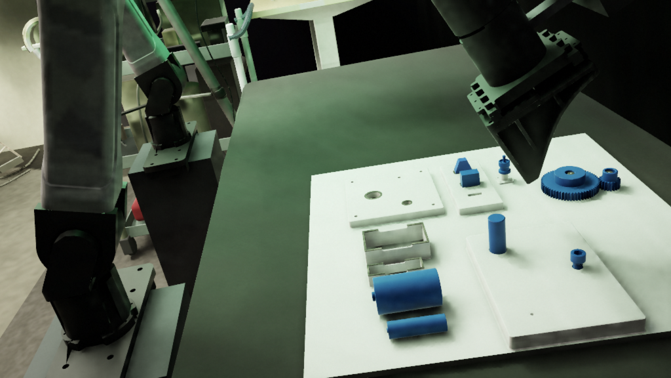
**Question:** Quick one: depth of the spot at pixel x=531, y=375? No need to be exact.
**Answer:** ~43 centimetres

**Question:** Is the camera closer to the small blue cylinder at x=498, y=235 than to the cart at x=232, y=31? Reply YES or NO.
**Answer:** YES

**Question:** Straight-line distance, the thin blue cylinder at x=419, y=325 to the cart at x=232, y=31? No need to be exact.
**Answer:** ~162 centimetres

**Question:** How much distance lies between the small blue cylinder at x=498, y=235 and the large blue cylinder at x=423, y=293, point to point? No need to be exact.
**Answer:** ~10 centimetres

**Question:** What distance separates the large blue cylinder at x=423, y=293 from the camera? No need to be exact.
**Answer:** ~48 centimetres

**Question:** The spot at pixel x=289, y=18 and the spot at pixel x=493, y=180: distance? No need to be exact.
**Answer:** ~177 centimetres

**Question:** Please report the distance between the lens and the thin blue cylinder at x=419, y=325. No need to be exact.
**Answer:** ~46 centimetres

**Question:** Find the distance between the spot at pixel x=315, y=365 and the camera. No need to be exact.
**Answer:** ~46 centimetres

